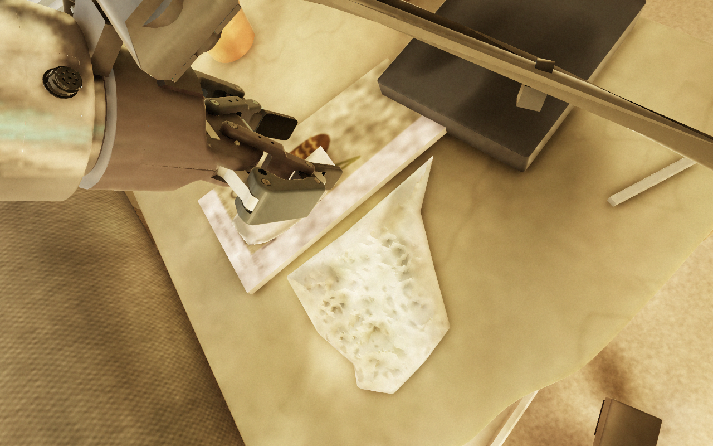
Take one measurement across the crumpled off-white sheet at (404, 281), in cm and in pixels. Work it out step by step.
Physical size ≈ 11.3 cm
Opposite edges: (356, 223), (446, 332)
Apparent size = sqrt((446 - 356)^2 + (332 - 223)^2) = 141 px
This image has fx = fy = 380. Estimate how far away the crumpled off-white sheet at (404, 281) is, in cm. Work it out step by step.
Distance = focal length * physical size / apparent size = 380 * 11.3 / 141 = 30.5 cm
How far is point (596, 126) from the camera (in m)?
0.32
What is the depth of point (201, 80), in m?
0.28
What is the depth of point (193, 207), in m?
0.41
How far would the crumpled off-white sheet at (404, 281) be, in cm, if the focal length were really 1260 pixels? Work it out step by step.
Distance = focal length * physical size / apparent size = 1260 * 11.3 / 141 = 101.0 cm
